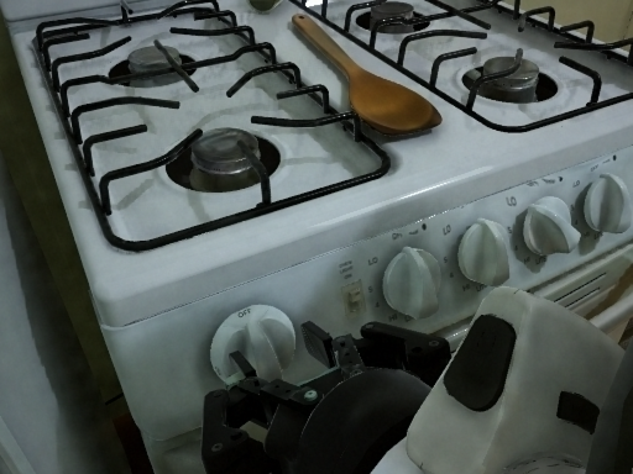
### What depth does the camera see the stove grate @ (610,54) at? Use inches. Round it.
25 in

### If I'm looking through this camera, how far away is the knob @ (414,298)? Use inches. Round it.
17 in

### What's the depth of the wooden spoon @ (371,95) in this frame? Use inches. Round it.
21 in

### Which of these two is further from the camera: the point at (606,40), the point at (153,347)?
The point at (606,40)

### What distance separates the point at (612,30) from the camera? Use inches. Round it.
64 in

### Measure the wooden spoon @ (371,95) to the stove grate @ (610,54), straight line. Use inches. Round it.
12 in

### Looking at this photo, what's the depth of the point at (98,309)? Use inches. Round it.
14 in

